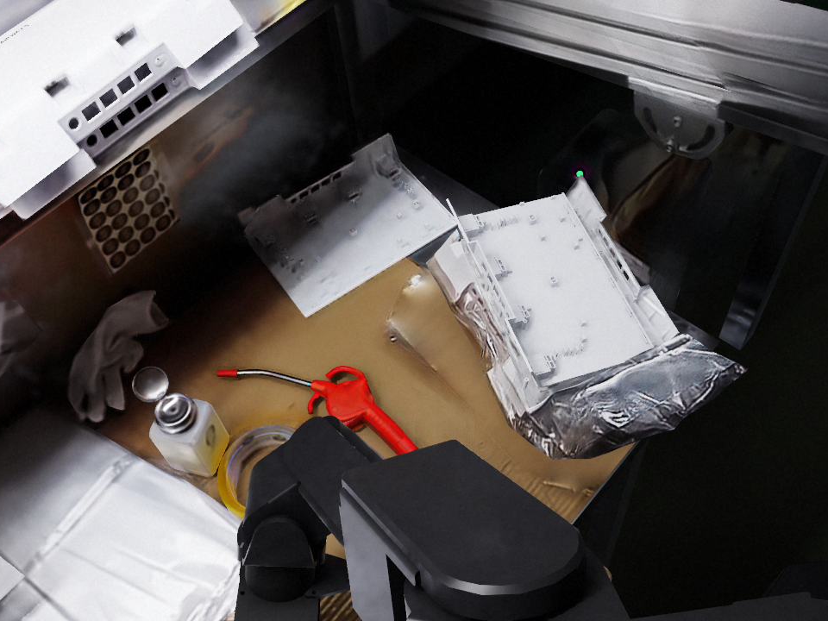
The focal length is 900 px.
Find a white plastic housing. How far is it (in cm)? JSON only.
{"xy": [559, 295], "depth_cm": 95.4}
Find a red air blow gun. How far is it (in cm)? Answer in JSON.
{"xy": [344, 405], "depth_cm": 96.4}
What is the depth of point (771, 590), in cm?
143.4
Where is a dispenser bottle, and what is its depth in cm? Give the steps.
Location: (192, 450)
Edge pixels: (164, 457), (223, 424)
Apparent span = sqrt((223 - 164)^2 + (457 - 424)^2) = 68 px
Physical span ≈ 6.7 cm
Depth = focal length * physical span / apparent span = 900 * 6.7 / 68 = 88.7 cm
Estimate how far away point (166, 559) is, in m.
0.88
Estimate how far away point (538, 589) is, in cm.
40.4
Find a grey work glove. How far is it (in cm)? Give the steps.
Location: (92, 363)
Edge pixels: (80, 420), (146, 290)
Apparent span = sqrt((146 - 80)^2 + (420 - 290)^2) = 146 px
Physical span ≈ 15.6 cm
Depth = focal length * physical span / apparent span = 900 * 15.6 / 146 = 96.2 cm
